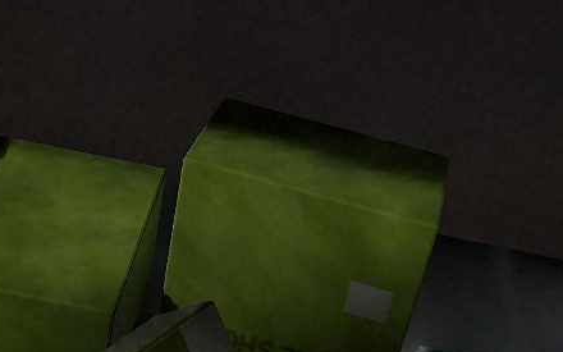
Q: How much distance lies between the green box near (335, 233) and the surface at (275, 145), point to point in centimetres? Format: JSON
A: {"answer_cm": 5.5}
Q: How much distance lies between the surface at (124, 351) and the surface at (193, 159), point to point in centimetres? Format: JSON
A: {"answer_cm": 10.7}
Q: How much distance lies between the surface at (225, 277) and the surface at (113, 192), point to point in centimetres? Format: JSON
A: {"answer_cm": 9.3}
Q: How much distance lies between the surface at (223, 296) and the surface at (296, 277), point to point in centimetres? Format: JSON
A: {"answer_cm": 4.0}
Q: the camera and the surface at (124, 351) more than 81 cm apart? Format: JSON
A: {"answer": false}
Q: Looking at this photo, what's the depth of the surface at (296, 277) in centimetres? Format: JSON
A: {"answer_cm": 47.7}
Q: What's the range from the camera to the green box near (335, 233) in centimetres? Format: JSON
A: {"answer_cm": 46.2}
